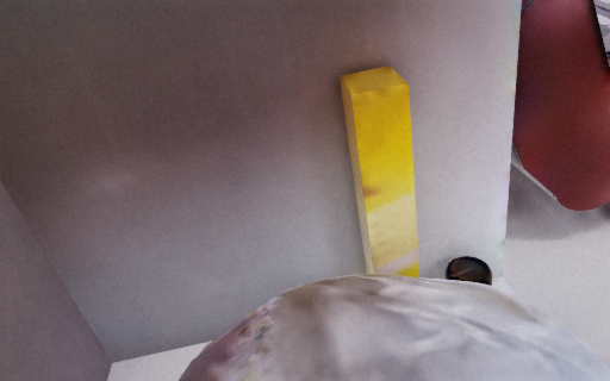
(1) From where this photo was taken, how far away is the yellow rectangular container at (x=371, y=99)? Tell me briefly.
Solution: About 27.5 cm.
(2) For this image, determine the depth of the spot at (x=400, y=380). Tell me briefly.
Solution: 22.7 cm from the camera.
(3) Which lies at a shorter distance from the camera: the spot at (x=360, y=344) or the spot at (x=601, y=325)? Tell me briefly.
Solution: Closer: the spot at (x=360, y=344)
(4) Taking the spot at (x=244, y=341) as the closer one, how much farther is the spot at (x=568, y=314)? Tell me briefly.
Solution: Estimated 12.3 cm.
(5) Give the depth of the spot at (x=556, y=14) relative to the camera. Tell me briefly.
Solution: Around 33.1 cm.
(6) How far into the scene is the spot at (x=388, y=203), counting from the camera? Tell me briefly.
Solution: Close to 31.5 cm.
